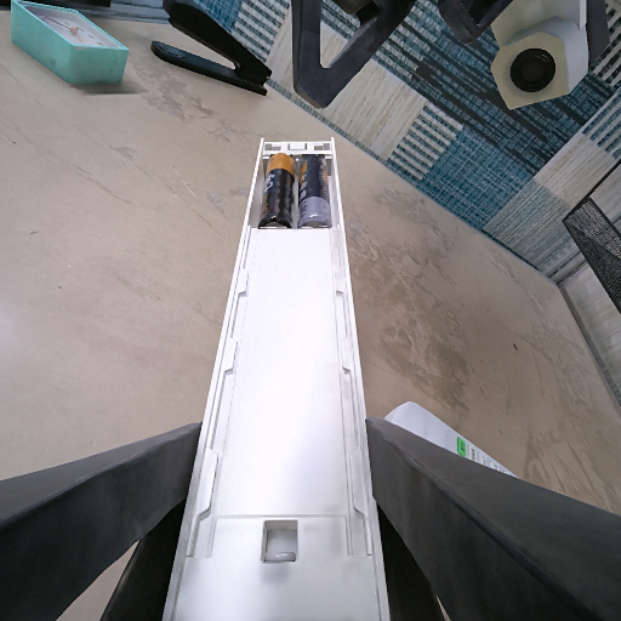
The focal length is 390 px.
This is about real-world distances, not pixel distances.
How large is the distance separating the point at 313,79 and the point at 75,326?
0.482ft

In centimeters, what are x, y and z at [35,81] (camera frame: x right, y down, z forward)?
(-20.0, -16.7, 28.8)

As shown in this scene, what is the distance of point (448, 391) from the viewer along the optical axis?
283mm

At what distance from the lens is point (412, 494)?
3.9 cm

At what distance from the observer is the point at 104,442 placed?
0.148 metres

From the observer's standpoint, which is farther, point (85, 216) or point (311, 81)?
point (85, 216)

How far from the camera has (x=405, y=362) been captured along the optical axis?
28.1 cm

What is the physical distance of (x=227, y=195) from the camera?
12.34 inches

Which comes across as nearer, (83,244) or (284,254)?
(284,254)

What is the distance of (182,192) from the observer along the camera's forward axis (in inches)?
11.25

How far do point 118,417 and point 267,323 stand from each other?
10.6 cm

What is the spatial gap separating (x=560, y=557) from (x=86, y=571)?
3.7 cm

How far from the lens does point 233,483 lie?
0.061 metres

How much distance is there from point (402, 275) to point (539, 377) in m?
0.161

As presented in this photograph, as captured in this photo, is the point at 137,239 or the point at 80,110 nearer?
the point at 137,239

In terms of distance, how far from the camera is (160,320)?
199 millimetres

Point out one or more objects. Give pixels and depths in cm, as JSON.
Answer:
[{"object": "mint green alarm clock", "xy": [46, 39], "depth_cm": 29.4}, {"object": "black stapler", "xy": [212, 38], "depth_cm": 45.4}]

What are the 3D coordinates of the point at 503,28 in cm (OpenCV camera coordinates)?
(9.4, -13.7, 19.2)
